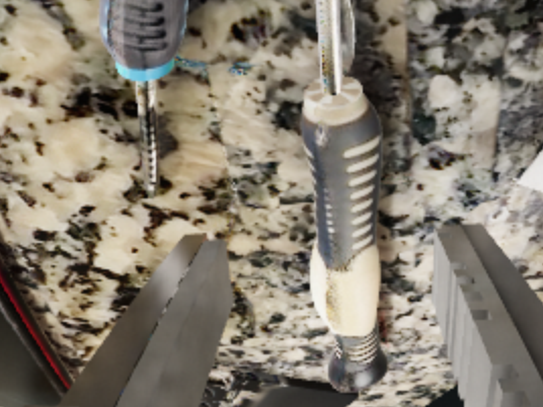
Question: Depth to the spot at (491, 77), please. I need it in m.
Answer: 0.084 m

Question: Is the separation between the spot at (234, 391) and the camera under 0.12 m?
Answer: no

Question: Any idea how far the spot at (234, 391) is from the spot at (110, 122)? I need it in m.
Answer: 0.113 m

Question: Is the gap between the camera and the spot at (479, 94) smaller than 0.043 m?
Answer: no

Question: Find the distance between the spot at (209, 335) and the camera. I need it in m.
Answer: 0.068 m

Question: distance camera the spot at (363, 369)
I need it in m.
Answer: 0.139 m

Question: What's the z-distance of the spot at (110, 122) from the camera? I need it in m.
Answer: 0.097 m

